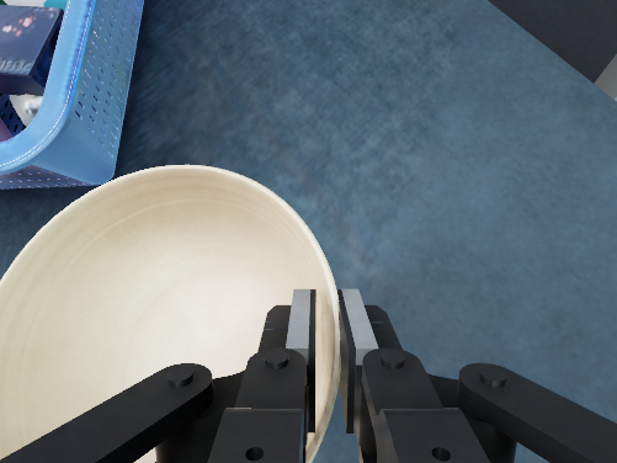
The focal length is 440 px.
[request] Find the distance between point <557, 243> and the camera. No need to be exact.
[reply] 0.27 m
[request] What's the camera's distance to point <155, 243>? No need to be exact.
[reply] 0.17 m
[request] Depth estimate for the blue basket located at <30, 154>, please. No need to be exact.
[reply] 0.22 m
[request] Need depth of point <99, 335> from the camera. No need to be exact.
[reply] 0.17 m
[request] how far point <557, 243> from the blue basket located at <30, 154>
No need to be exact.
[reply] 0.30 m
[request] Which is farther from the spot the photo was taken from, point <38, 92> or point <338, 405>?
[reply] point <38, 92>
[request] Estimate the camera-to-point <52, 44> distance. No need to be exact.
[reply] 0.31 m
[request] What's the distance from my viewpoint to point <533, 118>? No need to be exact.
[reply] 0.30 m
